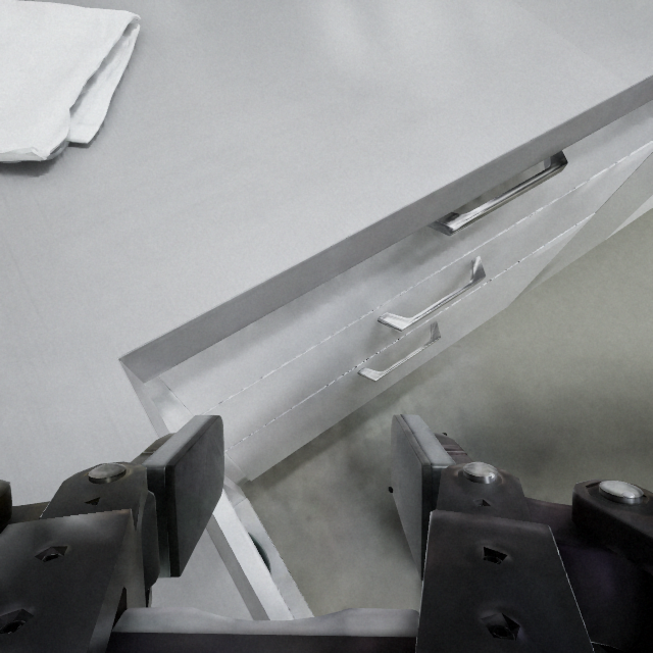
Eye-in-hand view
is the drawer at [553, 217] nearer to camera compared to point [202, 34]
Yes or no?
no
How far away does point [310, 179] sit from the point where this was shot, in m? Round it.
0.26 meters
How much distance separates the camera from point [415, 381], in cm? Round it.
119 centimeters
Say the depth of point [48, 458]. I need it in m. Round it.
0.19 meters
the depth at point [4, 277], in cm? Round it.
22 centimeters
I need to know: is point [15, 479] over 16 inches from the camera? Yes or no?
no
